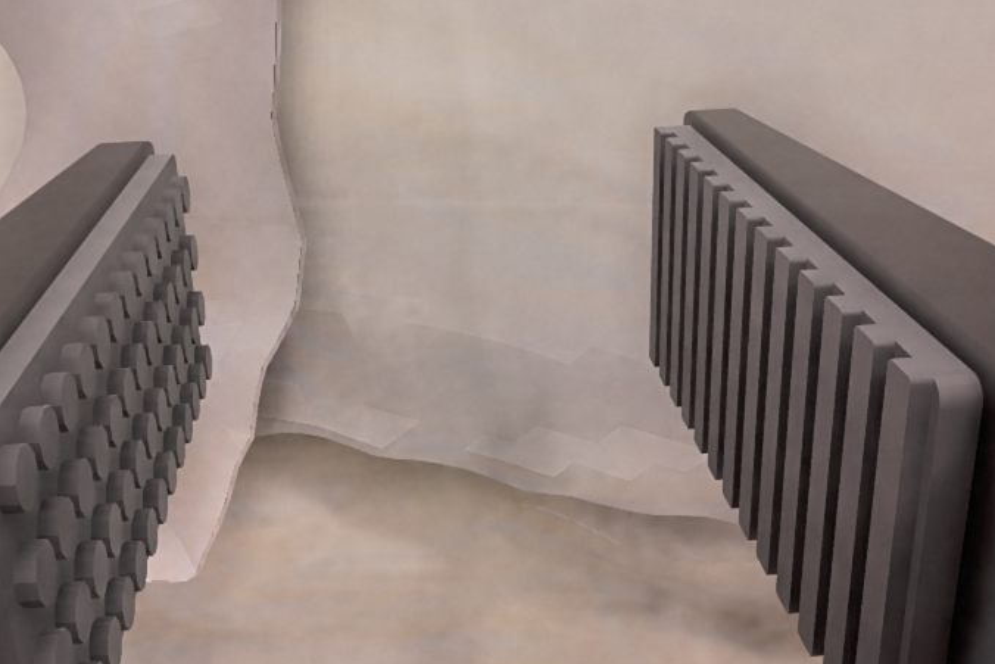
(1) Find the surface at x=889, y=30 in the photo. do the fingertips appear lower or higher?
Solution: lower
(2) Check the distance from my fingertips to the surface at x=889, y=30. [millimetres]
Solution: 72
